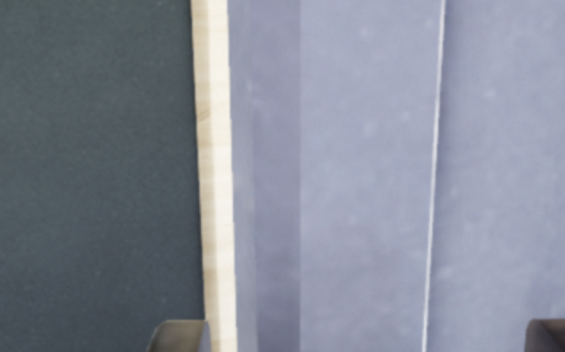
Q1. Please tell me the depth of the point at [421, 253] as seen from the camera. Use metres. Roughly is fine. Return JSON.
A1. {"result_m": 0.09}

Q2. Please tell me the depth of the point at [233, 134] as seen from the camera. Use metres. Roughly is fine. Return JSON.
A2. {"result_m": 0.10}

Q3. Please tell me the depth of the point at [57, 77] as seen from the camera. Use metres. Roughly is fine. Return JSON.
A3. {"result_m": 0.28}

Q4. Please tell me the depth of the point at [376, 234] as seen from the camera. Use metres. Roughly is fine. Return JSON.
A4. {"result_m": 0.09}

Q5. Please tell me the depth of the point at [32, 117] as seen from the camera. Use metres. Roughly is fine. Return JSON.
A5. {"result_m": 0.28}

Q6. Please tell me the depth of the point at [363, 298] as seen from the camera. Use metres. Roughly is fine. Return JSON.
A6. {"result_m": 0.09}

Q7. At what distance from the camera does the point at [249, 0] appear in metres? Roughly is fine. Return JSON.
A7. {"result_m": 0.08}

